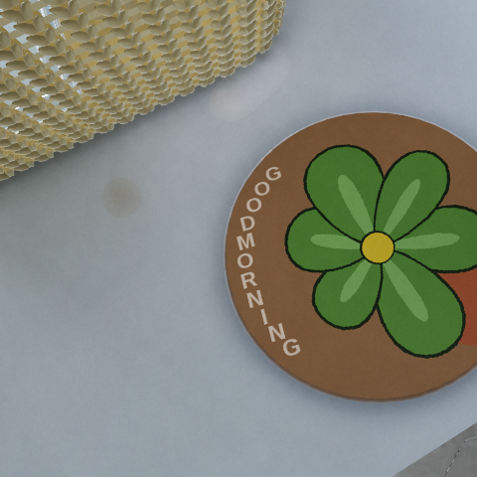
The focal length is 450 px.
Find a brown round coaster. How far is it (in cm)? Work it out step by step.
Position in the image: (378, 239)
Edges: (375, 111), (375, 402)
Size in the image = 402 − 111 = 291 px
Physical size ≈ 9.6 cm
Depth = focal length × physical size ÷ size in the image = 450 × 9.6 ÷ 291 = 14.8 cm
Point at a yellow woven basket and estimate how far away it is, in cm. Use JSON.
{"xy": [121, 68], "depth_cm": 14.2}
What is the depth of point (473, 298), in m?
0.14
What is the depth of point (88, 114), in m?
0.16
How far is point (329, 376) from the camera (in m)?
0.14
